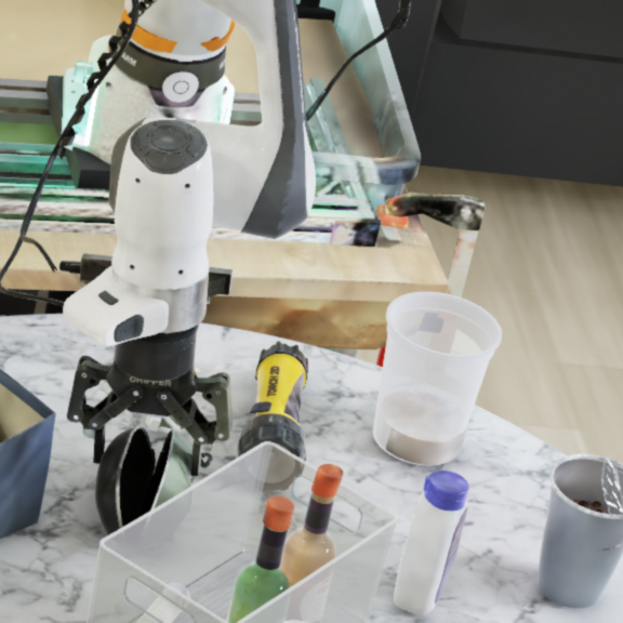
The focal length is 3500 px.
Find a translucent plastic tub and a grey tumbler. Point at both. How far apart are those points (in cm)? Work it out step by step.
Translucent plastic tub: at (412, 397), depth: about 341.7 cm
Grey tumbler: at (565, 578), depth: about 327.8 cm
Offset across the image: about 21.4 cm
Depth offset = 341.7 - 327.8 = 13.9 cm
Distance = sqrt(offset across the image^2 + depth offset^2) = sqrt(21.4^2 + 13.9^2) = 25.5 cm
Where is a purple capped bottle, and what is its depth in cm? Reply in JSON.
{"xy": [422, 552], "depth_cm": 320.5}
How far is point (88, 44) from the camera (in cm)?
391.4
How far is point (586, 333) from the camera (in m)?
5.152
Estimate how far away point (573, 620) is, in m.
3.286
